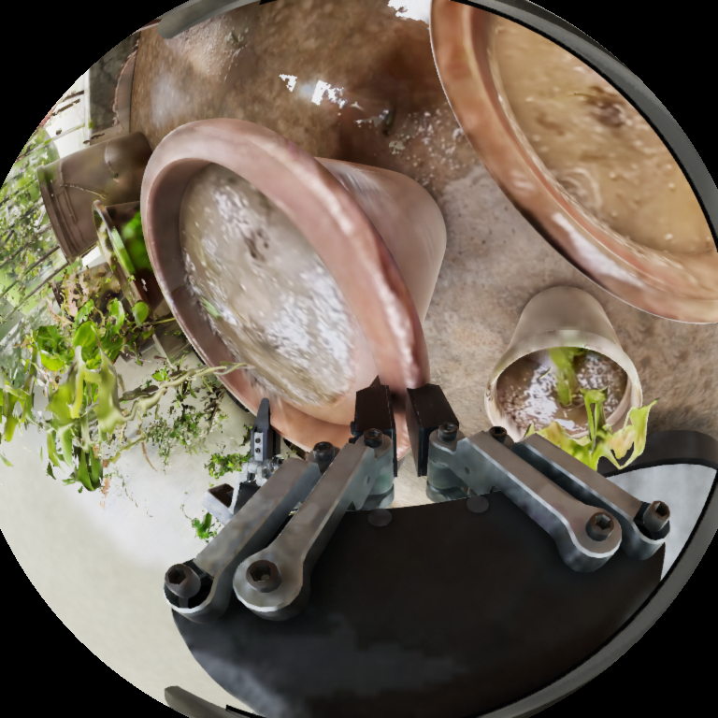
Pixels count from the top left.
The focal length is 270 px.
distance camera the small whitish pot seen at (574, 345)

~13.7 cm.

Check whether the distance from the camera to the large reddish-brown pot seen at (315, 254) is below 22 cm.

Yes.

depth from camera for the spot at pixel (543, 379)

~18.5 cm.

